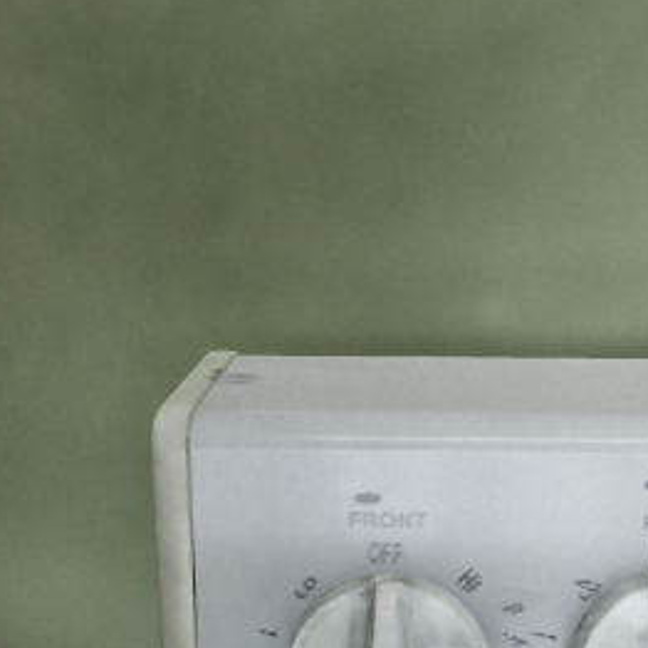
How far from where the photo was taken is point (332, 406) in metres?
0.160

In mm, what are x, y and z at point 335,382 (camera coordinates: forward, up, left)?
(178, -20, -5)

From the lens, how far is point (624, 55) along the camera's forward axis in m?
0.245

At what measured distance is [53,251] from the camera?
0.288m

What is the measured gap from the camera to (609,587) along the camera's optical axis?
0.136 metres

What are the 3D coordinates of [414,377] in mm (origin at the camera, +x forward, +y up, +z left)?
(179, -19, -28)

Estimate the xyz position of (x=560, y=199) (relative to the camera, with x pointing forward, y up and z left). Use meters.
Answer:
(0.257, 0.044, -0.097)

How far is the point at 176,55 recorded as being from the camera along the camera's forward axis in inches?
10.47

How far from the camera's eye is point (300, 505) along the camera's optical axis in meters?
0.150

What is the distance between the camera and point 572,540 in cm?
13.9

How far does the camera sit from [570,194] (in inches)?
10.08

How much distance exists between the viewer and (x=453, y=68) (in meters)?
0.254
